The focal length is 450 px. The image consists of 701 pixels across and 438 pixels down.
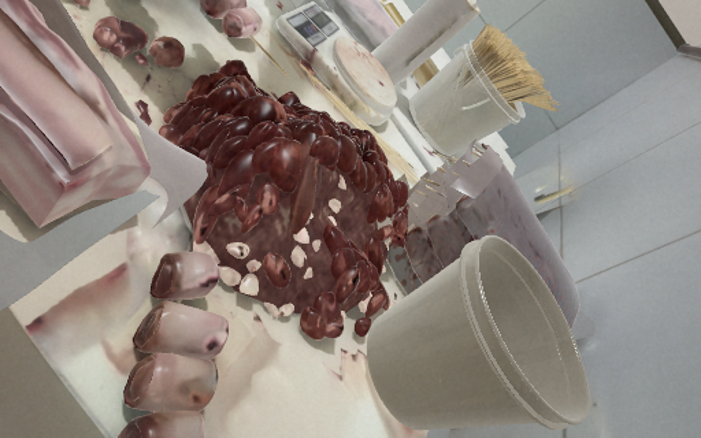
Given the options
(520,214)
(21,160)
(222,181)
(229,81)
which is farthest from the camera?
(520,214)

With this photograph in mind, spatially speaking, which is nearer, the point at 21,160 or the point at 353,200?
the point at 21,160

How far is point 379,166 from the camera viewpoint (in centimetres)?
52.0

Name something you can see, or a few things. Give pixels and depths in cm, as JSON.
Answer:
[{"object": "pink pork belly strip", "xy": [54, 108], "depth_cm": 28.2}, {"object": "plastic tub", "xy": [444, 353], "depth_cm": 38.8}, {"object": "meat skewer", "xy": [170, 403], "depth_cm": 27.7}]

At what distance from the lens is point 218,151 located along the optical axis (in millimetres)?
383

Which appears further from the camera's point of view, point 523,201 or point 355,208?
point 523,201

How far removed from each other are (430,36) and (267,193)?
54.9cm

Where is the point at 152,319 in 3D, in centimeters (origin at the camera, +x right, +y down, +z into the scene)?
(-13.6, 6.9, 30.6)

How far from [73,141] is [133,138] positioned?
0.175ft

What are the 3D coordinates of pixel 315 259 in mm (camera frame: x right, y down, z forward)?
(-35, 40, 440)

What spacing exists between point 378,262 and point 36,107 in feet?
1.139

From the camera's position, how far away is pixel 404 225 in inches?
21.16

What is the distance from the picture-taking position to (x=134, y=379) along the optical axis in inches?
11.12

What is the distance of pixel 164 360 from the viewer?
11.12 inches

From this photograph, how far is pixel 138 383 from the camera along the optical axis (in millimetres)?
278

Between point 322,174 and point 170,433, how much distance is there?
0.269 metres

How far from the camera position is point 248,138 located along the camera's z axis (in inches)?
15.38

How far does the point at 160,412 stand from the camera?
0.274 meters
